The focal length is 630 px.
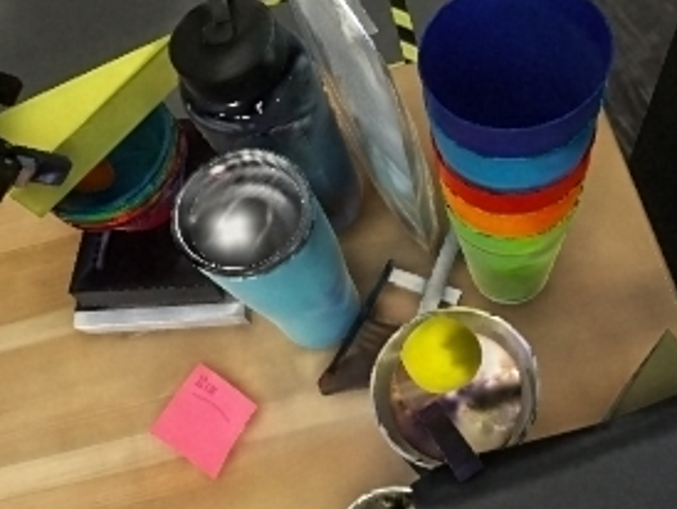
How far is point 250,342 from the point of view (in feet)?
1.782

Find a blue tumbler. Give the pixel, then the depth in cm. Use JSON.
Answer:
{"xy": [295, 270], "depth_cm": 38.1}

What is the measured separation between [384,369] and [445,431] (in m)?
0.068

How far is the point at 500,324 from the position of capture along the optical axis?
37.5 cm

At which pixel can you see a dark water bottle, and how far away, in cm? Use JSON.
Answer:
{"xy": [223, 85], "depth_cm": 39.5}

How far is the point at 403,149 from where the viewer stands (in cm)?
39.2

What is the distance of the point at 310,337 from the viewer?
1.621 feet

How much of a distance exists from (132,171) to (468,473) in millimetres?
393

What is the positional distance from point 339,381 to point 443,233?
156 millimetres

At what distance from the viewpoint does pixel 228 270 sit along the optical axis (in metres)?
0.367

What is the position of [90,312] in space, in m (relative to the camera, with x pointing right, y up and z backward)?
(-0.214, -0.054, -0.574)

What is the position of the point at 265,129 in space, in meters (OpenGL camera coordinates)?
(-0.045, 0.079, -0.419)

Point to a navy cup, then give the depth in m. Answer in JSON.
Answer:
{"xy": [529, 43], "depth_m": 0.333}

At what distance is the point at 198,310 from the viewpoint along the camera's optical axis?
1.798 feet

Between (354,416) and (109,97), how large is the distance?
0.974 ft

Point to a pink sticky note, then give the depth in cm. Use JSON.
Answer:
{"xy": [211, 433], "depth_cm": 51.5}

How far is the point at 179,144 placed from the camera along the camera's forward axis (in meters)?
0.508

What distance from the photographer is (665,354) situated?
12.62 inches

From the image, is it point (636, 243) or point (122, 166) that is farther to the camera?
point (122, 166)
